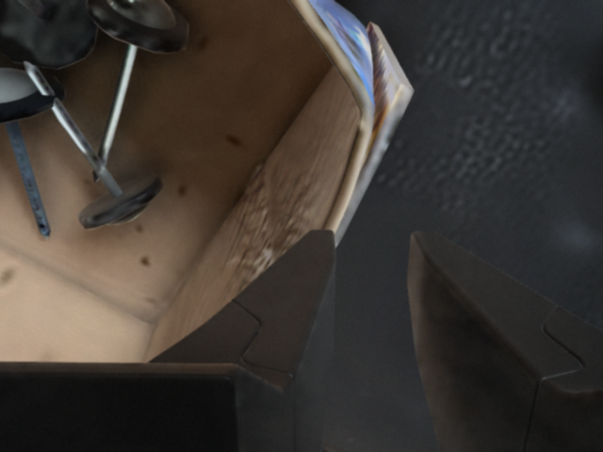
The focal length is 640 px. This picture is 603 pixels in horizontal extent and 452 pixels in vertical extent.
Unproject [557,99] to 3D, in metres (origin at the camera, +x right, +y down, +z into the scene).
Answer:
(0.077, -0.038, 0.190)

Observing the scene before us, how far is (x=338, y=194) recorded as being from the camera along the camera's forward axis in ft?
0.400

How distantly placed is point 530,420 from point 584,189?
16.0 cm

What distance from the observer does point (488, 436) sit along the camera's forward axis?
0.072 meters

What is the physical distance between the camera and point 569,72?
0.611 feet

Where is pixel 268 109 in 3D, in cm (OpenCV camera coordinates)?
(-1.0, -3.4, 18.9)

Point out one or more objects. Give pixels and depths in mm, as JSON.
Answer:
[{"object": "leaning nail", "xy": [107, 213], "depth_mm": 178}]

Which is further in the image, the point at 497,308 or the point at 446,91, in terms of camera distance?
the point at 446,91

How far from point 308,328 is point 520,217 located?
156 mm

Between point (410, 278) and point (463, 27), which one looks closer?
point (410, 278)

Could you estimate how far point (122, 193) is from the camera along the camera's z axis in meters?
0.189

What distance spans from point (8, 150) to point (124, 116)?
3.9 cm

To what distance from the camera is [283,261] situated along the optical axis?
91 millimetres

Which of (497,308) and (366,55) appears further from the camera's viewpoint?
(366,55)

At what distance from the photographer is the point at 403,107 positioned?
0.388 feet

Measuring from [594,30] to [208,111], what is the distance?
0.114 metres

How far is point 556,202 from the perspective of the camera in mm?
205

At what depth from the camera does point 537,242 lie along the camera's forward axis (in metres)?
0.211
